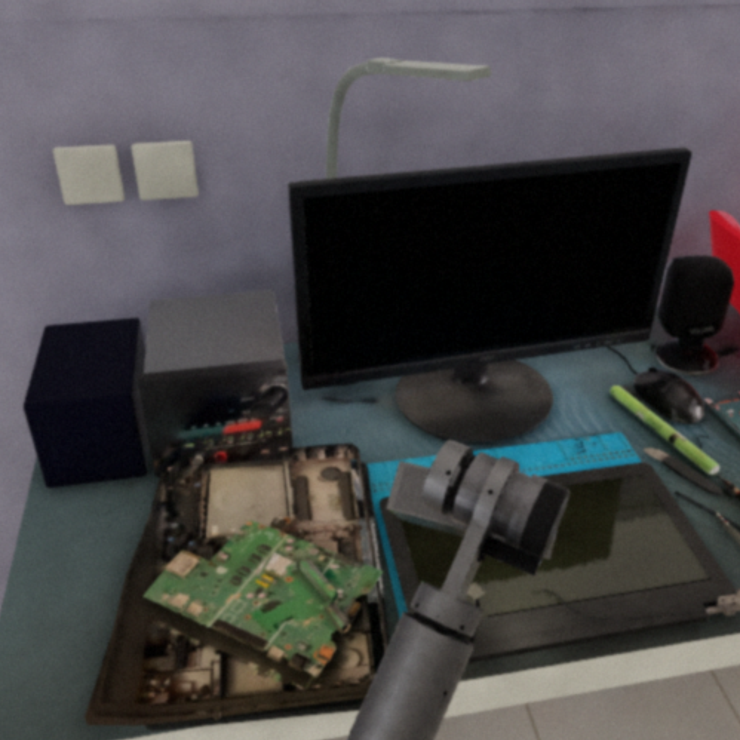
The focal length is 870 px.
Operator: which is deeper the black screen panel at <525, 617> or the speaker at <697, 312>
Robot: speaker
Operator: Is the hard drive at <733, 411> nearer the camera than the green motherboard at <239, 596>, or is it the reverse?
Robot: green motherboard
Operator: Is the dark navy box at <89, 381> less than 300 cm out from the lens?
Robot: Yes.
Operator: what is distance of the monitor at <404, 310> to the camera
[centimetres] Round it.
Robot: 112
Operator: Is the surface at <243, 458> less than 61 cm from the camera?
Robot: No.
